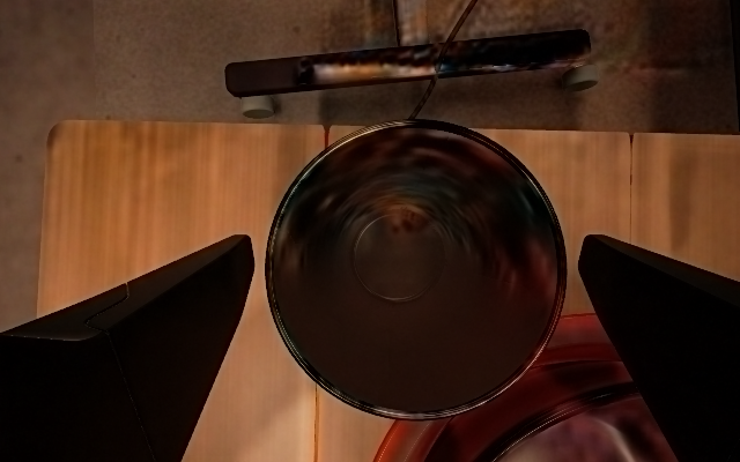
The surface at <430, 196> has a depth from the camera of 16.7 cm.
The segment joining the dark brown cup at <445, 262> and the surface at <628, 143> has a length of 10.7 cm.
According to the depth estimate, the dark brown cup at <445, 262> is 19.5 cm from the camera.
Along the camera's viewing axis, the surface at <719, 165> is 20.1 cm out.
